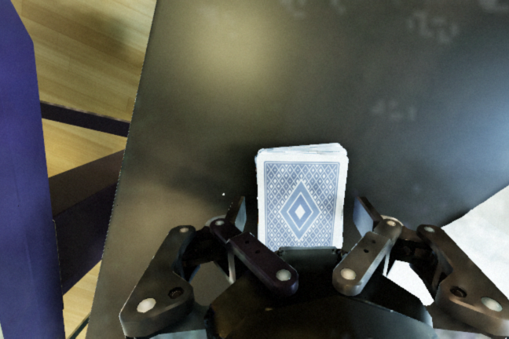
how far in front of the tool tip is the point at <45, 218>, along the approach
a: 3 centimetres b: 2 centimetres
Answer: a
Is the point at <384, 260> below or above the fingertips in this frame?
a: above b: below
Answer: b
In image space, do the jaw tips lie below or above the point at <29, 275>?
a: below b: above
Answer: b
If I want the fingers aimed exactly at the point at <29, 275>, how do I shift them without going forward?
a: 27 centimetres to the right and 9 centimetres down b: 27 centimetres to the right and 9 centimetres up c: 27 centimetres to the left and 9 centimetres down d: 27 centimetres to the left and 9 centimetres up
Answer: c
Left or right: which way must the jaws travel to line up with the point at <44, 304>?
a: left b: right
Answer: a
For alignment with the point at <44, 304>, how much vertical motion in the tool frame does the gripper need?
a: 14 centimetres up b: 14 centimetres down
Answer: b
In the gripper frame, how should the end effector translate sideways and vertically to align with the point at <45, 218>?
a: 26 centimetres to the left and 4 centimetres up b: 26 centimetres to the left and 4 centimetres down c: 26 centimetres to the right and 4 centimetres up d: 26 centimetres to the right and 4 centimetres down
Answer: b
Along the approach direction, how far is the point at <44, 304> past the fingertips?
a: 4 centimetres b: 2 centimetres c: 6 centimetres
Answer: b
